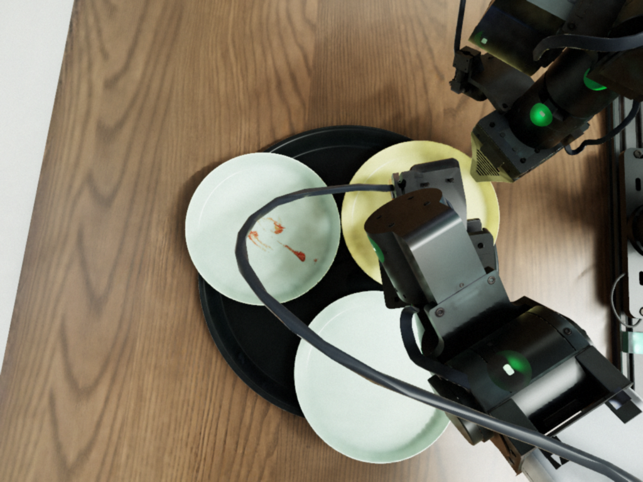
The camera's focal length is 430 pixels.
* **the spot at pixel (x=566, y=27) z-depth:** 296 mm.
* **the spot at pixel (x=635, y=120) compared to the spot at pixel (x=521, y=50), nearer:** The spot at pixel (x=521, y=50).
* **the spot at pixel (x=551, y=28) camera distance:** 309 mm.
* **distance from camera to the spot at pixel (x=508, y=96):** 413 mm.
